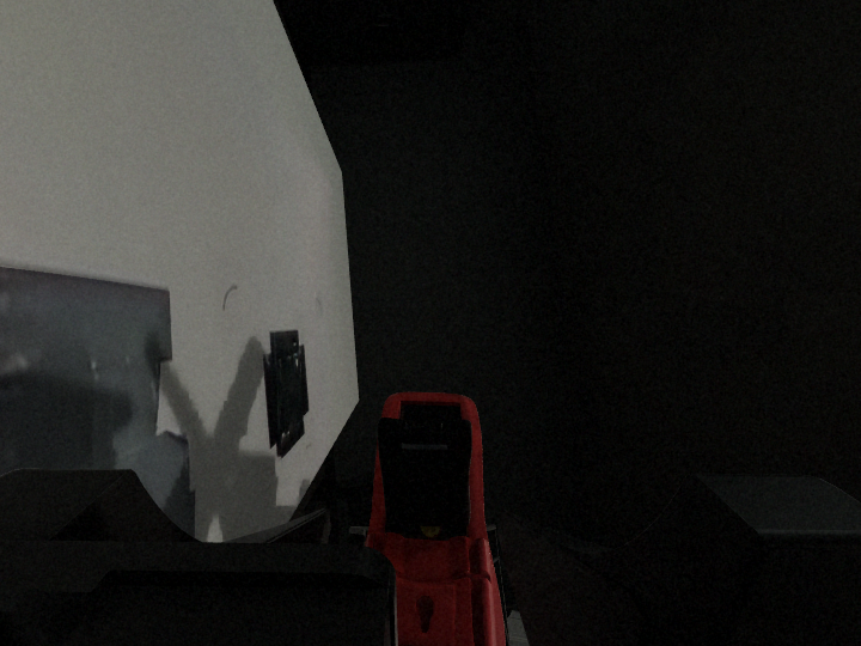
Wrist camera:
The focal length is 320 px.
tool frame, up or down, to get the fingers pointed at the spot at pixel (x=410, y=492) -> Down.
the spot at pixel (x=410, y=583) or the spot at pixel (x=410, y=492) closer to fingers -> The spot at pixel (x=410, y=492).
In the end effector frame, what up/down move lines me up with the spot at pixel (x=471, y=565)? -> 5.7 cm down.
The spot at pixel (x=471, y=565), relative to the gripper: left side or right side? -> Right.
